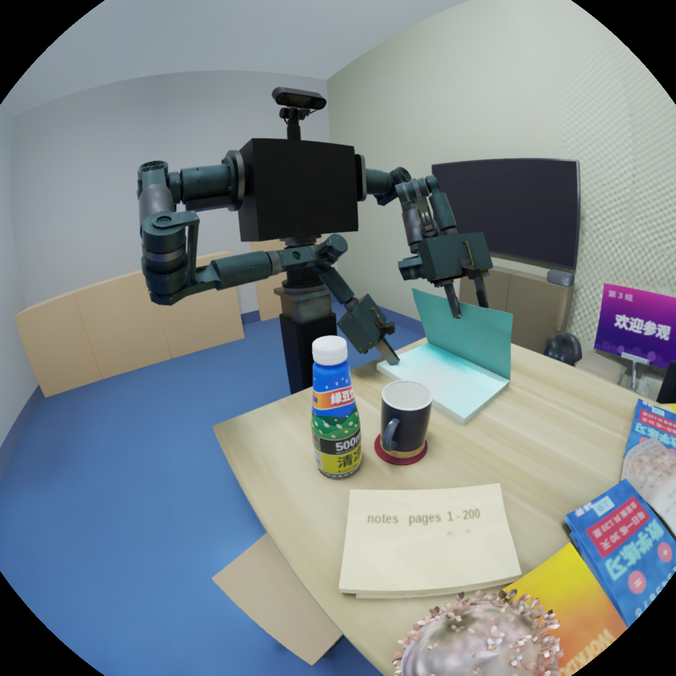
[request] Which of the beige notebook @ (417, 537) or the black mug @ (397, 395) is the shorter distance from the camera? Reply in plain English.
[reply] Between the beige notebook @ (417, 537) and the black mug @ (397, 395), the one that comes first in depth is the beige notebook.
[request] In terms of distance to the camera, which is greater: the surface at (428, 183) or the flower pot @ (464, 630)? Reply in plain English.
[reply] Of the surface at (428, 183) and the flower pot @ (464, 630), the more remote from the camera is the surface at (428, 183).
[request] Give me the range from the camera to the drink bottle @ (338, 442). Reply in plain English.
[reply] Measured from the camera, the drink bottle @ (338, 442) is 35.4 centimeters away.
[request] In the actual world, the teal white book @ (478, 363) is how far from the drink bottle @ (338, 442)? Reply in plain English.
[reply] Taking depth into account, the teal white book @ (478, 363) and the drink bottle @ (338, 442) are 43.7 centimeters apart.
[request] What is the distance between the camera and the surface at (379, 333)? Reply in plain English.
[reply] Along the camera's viewing axis, the surface at (379, 333) is 61.6 centimeters out.
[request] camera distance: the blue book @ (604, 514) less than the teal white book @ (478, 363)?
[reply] Yes.
